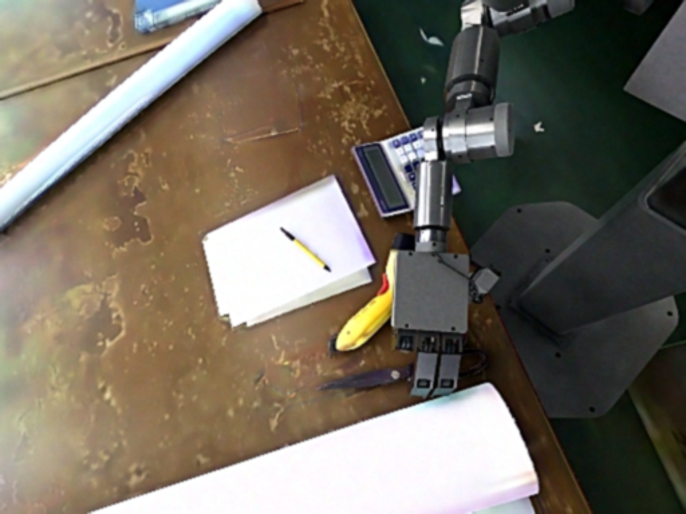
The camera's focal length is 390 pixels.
A straight line from the yellow cutter located at column 370, row 316 to the paper sheet located at column 255, row 252 would be 27.2 cm long.
The real-world length of the paper sheet located at column 255, row 252 comes to approximately 28.9 cm.
